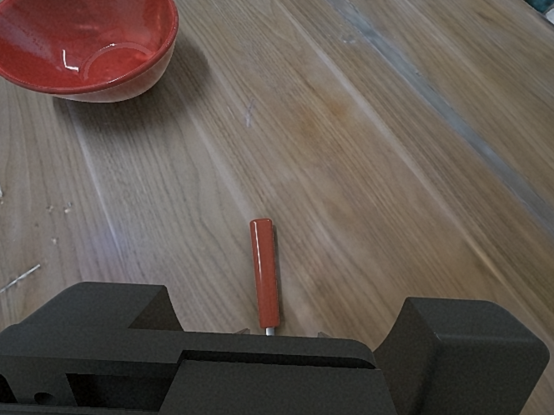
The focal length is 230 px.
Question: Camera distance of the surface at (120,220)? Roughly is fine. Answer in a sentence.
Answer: The estimated depth of the surface at (120,220) from the camera is 0.22 metres.

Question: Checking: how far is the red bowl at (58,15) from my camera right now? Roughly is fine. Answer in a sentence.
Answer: The red bowl at (58,15) lies at roughly 0.24 metres from the camera.

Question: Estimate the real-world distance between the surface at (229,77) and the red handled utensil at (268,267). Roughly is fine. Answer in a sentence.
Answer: Taking depth into account, the surface at (229,77) and the red handled utensil at (268,267) are 0.22 metres apart.

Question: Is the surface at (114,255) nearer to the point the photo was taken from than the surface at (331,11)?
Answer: yes

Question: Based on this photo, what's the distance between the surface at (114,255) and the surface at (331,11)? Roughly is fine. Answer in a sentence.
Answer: Measured in 3D, the distance from the surface at (114,255) to the surface at (331,11) is 0.39 metres.

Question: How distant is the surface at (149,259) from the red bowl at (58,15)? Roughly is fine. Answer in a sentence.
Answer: The real-world distance between the red bowl at (58,15) and the surface at (149,259) is approximately 0.28 metres.

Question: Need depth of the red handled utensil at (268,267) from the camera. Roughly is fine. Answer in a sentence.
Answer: From where the picture was taken, the red handled utensil at (268,267) is about 0.19 metres away.

